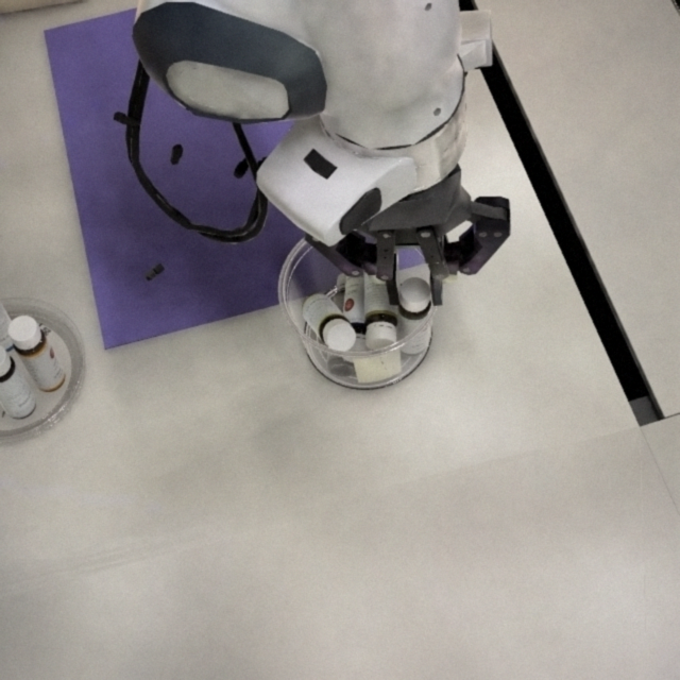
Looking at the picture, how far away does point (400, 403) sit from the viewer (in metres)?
1.16

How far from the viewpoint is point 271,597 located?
109.2cm

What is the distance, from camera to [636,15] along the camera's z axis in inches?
51.57

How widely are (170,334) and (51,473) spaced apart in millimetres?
139

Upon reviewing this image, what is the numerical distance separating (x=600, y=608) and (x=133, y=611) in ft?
1.05

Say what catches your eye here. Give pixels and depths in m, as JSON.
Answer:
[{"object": "white bottle", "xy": [12, 381], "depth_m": 1.133}]

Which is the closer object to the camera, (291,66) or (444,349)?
(291,66)

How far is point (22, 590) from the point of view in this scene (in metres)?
1.11

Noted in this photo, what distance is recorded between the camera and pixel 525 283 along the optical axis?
3.921ft

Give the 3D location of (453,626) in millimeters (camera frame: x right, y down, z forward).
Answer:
(76, 193, 1069)

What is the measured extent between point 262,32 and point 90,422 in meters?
0.43

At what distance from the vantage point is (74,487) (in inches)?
45.25

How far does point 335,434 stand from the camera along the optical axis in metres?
1.15

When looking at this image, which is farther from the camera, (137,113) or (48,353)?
(48,353)

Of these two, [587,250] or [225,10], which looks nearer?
[225,10]

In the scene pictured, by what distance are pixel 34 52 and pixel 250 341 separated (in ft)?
1.16

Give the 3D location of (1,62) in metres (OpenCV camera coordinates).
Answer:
(-0.289, -0.238, 1.355)

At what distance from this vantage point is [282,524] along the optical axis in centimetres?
111.8
